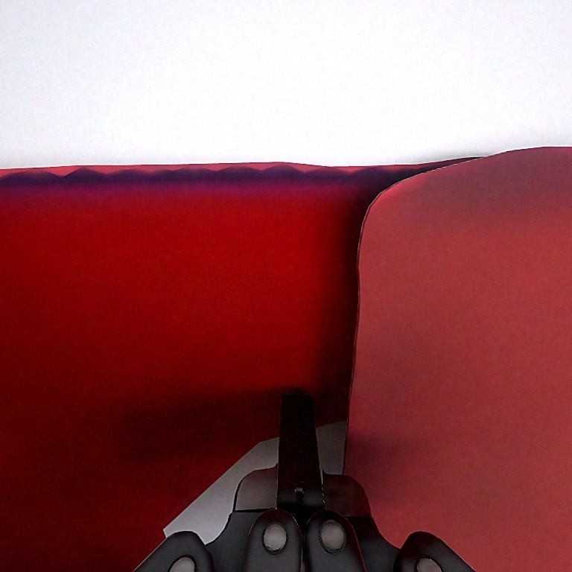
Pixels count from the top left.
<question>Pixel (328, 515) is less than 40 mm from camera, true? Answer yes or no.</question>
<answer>No.</answer>
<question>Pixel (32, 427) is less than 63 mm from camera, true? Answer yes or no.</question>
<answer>No.</answer>
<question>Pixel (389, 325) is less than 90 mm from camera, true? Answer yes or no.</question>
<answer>Yes.</answer>
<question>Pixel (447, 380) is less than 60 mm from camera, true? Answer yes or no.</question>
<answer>No.</answer>
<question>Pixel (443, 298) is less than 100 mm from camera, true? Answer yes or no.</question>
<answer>Yes.</answer>
